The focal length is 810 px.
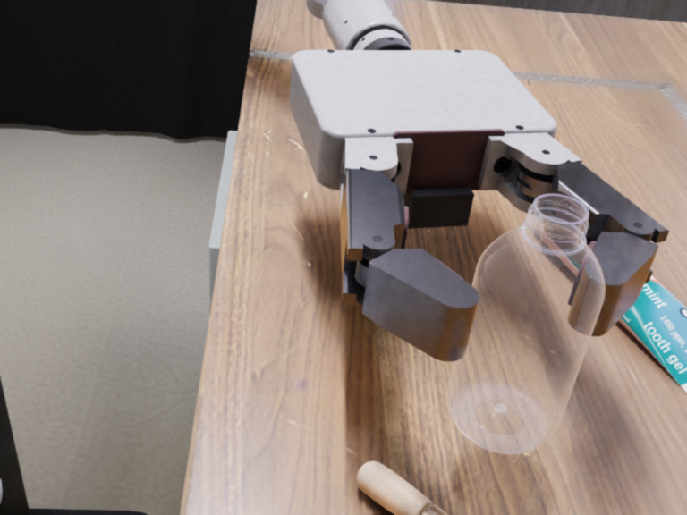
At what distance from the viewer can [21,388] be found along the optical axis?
1607 mm

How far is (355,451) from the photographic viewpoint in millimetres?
453

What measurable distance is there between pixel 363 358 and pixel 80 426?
118.1 cm

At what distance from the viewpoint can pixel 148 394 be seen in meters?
1.63

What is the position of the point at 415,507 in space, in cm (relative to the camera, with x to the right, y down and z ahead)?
(3.6, 12.4, 40.3)

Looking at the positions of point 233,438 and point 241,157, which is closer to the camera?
point 233,438

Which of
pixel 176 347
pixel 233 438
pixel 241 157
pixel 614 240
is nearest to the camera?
pixel 614 240

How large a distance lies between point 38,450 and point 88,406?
0.425 feet

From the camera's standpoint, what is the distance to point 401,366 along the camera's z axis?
510 millimetres

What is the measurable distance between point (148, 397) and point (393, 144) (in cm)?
126.5

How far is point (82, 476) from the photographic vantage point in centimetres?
145.7

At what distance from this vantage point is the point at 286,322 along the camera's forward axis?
0.53 meters

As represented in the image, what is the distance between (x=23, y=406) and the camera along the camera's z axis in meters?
1.57

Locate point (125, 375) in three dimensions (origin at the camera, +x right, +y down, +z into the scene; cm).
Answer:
(-44.6, 24.1, 166.3)

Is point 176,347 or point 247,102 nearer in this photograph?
point 247,102

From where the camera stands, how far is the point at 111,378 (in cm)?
165.1

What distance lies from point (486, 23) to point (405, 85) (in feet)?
1.72
